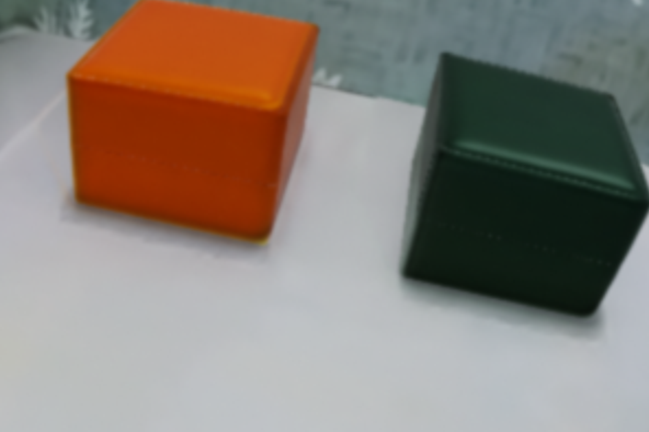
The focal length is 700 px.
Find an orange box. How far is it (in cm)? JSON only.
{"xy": [145, 88], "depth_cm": 30.1}
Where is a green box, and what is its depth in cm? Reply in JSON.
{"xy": [531, 202], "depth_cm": 28.3}
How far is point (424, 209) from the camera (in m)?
0.301
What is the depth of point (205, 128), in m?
0.305
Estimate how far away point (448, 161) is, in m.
0.283
